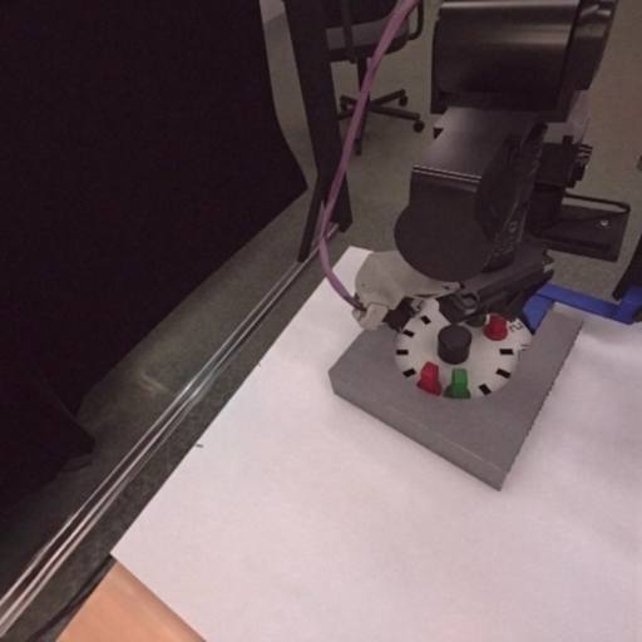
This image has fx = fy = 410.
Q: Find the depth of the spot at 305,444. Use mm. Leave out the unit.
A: 446
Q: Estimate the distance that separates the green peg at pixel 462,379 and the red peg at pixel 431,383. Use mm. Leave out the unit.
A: 30
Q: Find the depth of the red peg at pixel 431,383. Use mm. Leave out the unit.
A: 398
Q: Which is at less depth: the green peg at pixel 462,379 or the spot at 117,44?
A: green peg at pixel 462,379
